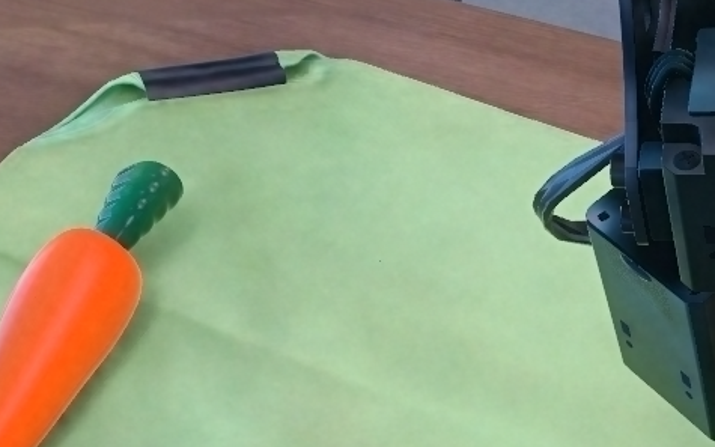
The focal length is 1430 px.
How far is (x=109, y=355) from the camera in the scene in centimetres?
38.8

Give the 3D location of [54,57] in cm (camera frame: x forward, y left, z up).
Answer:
(49.6, 10.4, 5.7)

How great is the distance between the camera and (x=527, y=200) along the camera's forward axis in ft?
1.508

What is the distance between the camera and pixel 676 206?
211mm

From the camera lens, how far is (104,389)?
0.379 meters

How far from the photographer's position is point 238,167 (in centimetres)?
45.7

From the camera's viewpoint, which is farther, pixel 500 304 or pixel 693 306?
pixel 500 304

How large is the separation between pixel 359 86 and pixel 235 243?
9.5 cm

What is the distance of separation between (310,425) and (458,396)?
4.2 cm

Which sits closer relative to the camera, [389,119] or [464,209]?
[464,209]

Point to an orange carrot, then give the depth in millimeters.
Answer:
(91, 291), 373 millimeters

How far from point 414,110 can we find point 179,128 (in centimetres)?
8.1

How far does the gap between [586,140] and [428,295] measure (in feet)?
0.333

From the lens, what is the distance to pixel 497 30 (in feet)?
1.772

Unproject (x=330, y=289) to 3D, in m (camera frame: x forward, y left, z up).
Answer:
(0.418, 0.008, -0.019)

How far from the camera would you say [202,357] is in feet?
1.282

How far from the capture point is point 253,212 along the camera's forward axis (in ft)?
1.446
